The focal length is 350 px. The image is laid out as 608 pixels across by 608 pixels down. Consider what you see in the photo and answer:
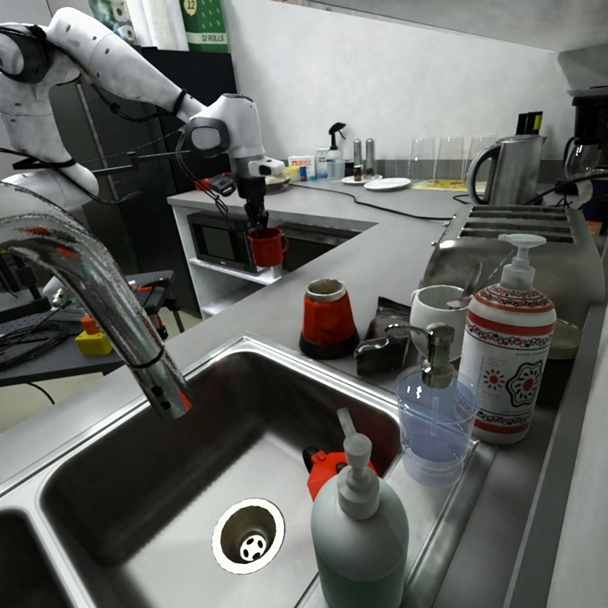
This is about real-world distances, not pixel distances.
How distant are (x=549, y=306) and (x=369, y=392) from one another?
26.8 cm

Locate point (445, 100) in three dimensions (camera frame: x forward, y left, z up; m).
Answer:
(1.718, -0.685, 0.987)

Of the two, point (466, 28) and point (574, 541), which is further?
point (466, 28)

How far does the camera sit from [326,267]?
1000 millimetres

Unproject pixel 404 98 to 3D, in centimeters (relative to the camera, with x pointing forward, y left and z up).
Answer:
(183.4, -52.0, 106.0)

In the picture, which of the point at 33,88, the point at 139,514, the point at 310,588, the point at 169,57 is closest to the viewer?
the point at 310,588

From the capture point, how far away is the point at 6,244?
5.00 inches

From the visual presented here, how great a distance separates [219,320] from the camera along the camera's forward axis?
796 mm

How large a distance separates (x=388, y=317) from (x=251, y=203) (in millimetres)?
483

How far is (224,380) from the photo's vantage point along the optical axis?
68.4cm

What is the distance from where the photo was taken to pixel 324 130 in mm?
2209

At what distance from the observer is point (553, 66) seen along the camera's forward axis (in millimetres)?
1427

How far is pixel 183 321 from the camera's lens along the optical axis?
2.705m

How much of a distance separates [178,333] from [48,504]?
2185 millimetres

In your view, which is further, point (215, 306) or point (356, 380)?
point (215, 306)

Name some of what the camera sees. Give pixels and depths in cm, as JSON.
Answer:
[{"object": "patterned white soap bottle", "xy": [506, 371], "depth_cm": 40.3}, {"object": "green soap bottle", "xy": [351, 561], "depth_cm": 24.8}, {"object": "clear soap dispenser", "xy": [456, 402], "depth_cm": 34.9}, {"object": "red mug", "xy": [264, 255], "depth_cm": 93.3}, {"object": "faucet", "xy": [35, 242], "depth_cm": 14.6}, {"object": "shaker", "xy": [371, 153], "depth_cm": 192.8}]

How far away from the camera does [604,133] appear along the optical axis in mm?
1247

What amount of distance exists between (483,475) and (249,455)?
42.8cm
